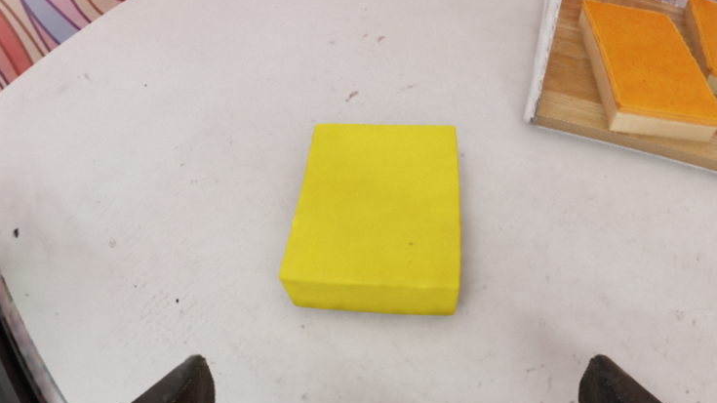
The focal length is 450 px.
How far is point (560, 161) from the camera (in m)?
0.23
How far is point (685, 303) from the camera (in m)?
0.17
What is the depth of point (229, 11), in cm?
35.1
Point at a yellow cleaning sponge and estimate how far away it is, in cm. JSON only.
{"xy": [360, 238], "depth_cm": 17.0}
